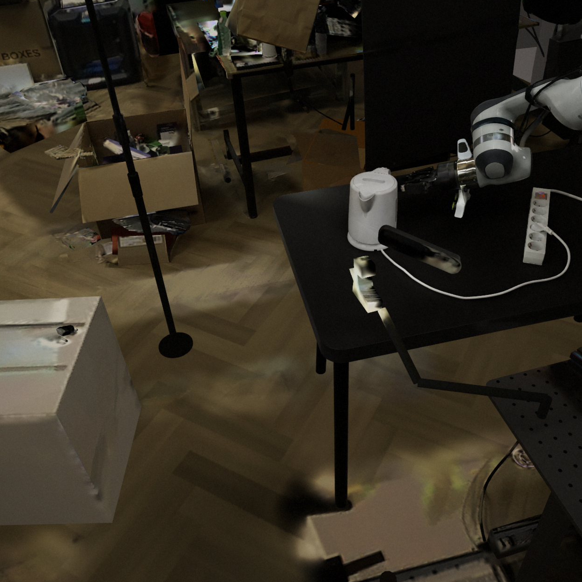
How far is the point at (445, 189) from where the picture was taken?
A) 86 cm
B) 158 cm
B)
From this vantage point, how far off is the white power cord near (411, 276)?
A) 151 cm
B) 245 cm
A)
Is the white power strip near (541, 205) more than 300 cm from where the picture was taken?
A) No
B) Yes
A)
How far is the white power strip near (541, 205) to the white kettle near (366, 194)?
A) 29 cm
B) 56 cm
B)
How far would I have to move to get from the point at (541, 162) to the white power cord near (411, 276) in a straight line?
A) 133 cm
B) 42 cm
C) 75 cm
C)
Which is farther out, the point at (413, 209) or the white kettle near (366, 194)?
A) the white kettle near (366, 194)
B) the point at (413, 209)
B)
